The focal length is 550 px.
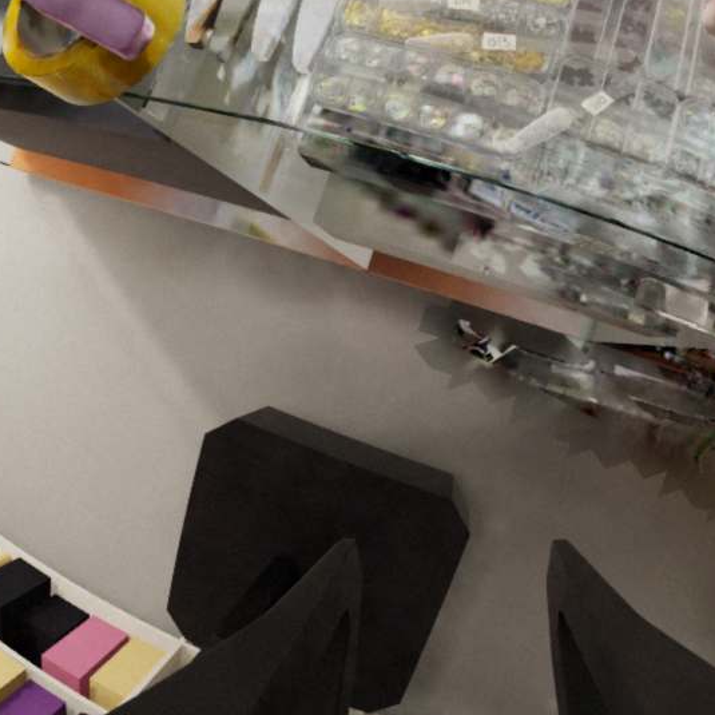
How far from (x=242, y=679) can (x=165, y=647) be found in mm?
1691

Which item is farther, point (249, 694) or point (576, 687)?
point (576, 687)

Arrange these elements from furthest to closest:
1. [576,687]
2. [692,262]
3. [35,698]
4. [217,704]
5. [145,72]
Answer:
[35,698]
[692,262]
[145,72]
[576,687]
[217,704]

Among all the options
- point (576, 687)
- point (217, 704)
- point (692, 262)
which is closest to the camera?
point (217, 704)

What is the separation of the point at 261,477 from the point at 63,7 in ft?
3.388

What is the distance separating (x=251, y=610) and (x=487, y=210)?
0.803m

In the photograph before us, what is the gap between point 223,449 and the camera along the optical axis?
45.96 inches

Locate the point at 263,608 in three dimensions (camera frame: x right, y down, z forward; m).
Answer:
(-0.185, 0.460, 0.937)

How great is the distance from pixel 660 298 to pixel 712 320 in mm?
64

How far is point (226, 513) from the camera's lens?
3.855 feet

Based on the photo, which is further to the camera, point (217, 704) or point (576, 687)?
point (576, 687)

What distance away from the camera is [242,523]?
1.169 m

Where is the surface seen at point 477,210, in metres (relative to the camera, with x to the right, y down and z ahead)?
(0.111, -0.138, 0.493)

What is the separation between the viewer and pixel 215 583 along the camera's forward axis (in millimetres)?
1192

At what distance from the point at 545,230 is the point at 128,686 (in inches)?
58.66

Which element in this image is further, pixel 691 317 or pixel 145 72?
pixel 691 317

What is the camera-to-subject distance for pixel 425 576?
110.0cm

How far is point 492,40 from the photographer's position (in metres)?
0.234

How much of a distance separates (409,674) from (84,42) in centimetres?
127.9

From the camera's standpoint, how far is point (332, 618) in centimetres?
8.7

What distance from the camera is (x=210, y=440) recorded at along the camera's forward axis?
1.172m

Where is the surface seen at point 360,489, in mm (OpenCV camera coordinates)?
(1, 273, 1116)

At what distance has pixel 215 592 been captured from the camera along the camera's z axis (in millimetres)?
1194
